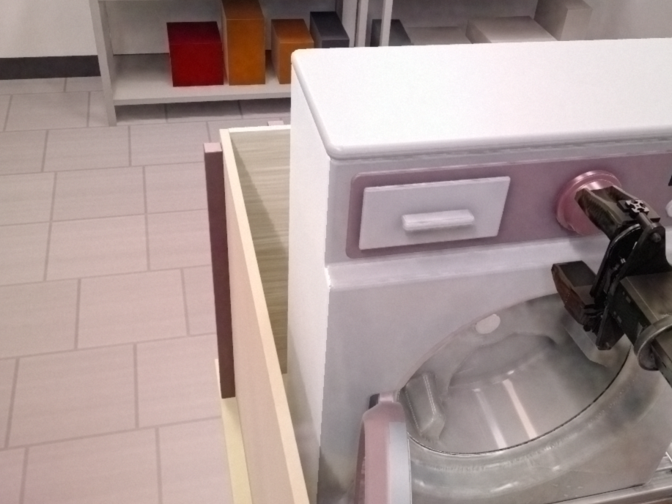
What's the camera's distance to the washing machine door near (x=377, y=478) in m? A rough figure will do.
roughly 0.44 m

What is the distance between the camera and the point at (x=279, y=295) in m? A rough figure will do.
roughly 1.01 m

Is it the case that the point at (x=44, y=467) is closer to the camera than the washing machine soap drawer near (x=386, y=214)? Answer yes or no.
no

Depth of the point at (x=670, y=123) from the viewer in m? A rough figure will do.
roughly 0.50 m

